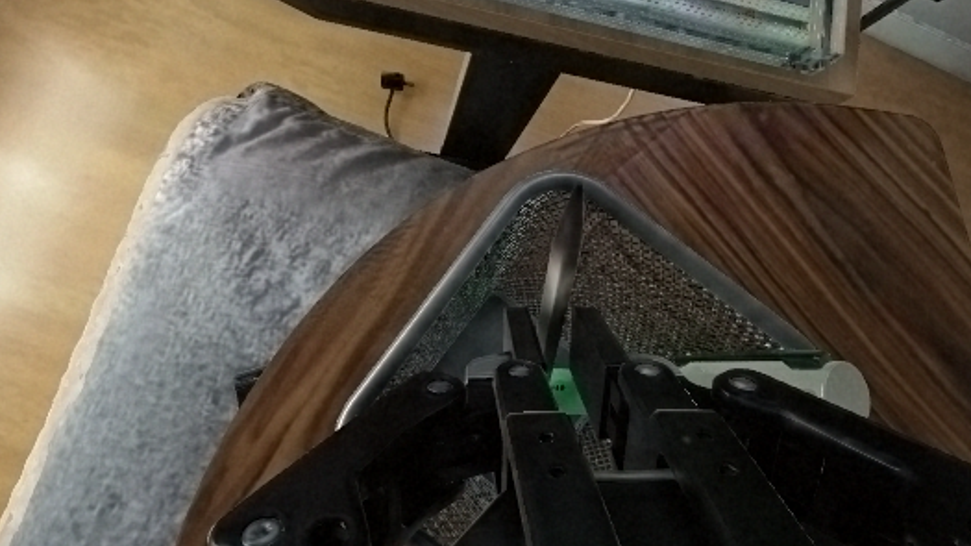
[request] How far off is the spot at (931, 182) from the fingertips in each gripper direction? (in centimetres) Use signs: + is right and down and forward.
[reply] [+21.5, -2.3, +13.1]
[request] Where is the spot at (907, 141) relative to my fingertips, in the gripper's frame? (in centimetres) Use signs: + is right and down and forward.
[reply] [+20.5, -4.2, +14.0]
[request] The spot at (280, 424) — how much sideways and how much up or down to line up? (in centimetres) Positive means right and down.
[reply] [-9.9, +5.9]
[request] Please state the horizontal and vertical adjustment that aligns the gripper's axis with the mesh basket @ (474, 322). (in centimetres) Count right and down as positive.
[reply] [-2.0, +2.6]
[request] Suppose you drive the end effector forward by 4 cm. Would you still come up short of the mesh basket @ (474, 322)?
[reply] yes
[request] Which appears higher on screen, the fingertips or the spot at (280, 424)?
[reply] the fingertips
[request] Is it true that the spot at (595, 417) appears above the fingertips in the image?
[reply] no
